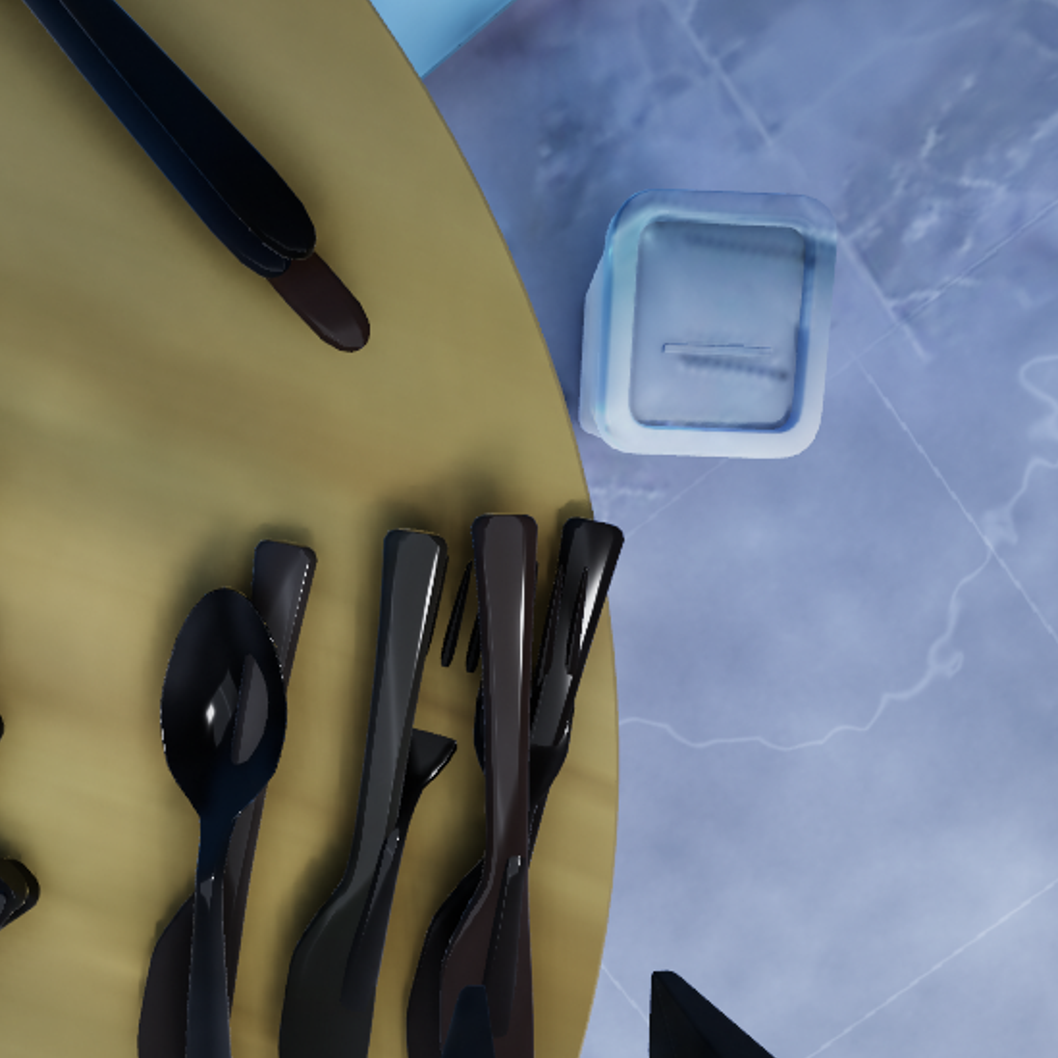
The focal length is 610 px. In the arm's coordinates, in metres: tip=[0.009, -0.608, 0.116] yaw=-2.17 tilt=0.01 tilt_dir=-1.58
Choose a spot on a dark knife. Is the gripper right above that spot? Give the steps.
Dark knife: pixel (496, 581)
Going straight down, the gripper lands at: (519, 816)
Error right in the picture ≈ -0.006 m
Error up in the picture ≈ 0.051 m
Picture right, in the arm's axes = (cos(yaw), sin(yaw)) = (cos(-2.17), sin(-2.17)) = (-0.564, -0.826)
Picture up, in the arm's axes = (-sin(yaw), cos(yaw)) = (0.826, -0.564)
Move = error right × picture right + error up × picture up = -0.006 × (-0.564, -0.826) + 0.051 × (0.826, -0.564) = (0.046, -0.024) m
Target = tip + move = (0.009, -0.608) + (0.046, -0.024) = (0.055, -0.632) m
Length of the move = √(0.046² + (-0.024)²) = 0.052 m
Lined up (within 0.02 m)? 0.052 ≥ 0.02, so no
